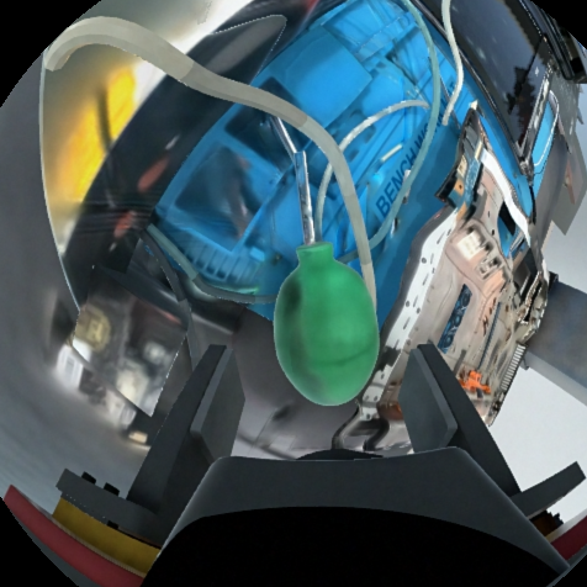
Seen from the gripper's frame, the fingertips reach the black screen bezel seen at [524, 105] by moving 8.6 inches right, 7.4 inches up and 6.0 inches forward.
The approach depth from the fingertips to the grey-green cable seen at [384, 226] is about 3.3 inches.
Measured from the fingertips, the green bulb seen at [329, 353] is 0.7 inches away.
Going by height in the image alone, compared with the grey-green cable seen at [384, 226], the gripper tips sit lower.
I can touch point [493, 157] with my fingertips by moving 5.2 inches right, 4.0 inches up and 4.0 inches forward.
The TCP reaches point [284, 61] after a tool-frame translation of 0.7 inches left, 5.4 inches up and 2.5 inches forward.
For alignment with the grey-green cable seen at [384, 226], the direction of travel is right.
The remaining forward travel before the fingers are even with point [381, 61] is 4.0 inches.
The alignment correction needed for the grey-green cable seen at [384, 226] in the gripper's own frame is 1.6 inches right and 1.7 inches up.
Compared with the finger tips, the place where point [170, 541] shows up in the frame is lower.
